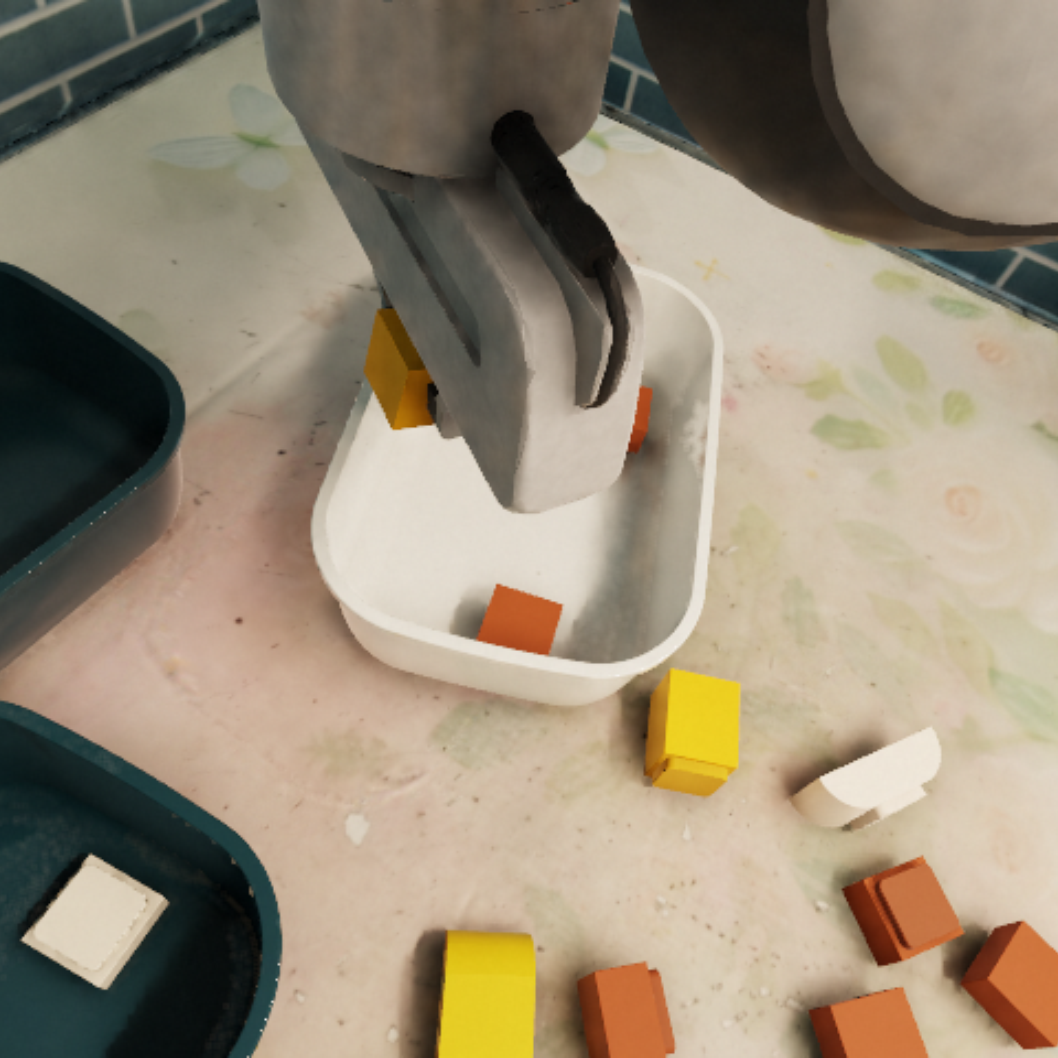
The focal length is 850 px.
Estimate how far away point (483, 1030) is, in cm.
28.8
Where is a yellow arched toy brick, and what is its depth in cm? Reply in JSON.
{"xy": [481, 1015], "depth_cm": 29.0}
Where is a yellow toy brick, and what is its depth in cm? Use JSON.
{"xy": [686, 708], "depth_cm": 35.9}
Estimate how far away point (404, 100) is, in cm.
18.9
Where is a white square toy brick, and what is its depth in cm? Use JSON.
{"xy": [93, 942], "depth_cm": 28.5}
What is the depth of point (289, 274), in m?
0.496
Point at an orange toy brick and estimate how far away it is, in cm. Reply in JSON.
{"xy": [920, 907], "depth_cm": 34.0}
